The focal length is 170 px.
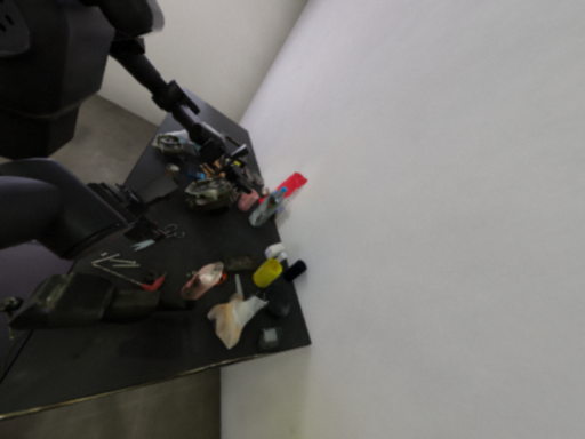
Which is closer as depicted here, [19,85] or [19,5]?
[19,5]

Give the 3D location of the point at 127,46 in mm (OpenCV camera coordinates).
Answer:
(-495, -519, 519)

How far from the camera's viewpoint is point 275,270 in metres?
0.800

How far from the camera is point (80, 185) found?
23.3 cm

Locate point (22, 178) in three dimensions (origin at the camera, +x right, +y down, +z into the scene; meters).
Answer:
(-0.298, -0.045, 0.191)

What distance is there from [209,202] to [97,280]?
45.7 cm

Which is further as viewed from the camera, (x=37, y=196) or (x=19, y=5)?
(x=19, y=5)

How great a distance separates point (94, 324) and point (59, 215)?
34.0cm

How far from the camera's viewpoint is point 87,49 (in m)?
0.340

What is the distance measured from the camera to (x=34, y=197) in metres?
0.186

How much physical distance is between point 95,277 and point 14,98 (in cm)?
34.2

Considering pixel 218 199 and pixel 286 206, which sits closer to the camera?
pixel 218 199

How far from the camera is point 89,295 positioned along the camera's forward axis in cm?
35.8

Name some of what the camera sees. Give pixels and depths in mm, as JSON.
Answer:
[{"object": "grey engine crankcase", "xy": [217, 205], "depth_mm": 804}, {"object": "large water bottle", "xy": [273, 204], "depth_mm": 946}, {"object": "pink drink bottle", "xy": [197, 284], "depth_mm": 491}]

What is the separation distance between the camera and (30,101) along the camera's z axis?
300 millimetres

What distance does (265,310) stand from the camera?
706 millimetres

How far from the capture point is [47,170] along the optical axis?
0.691ft
